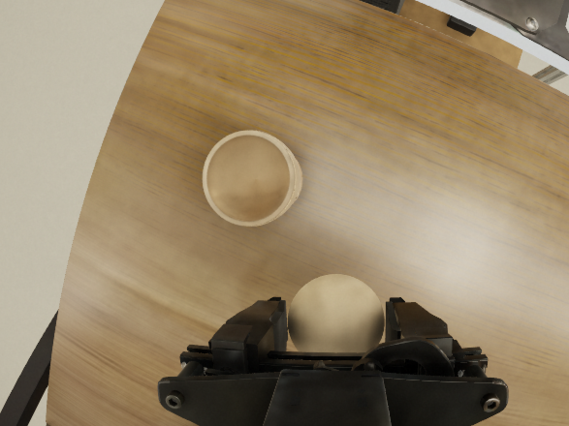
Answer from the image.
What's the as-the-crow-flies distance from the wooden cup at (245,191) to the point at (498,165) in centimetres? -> 15.6
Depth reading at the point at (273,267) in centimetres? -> 25.3
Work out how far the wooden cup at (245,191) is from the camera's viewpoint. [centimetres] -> 21.3
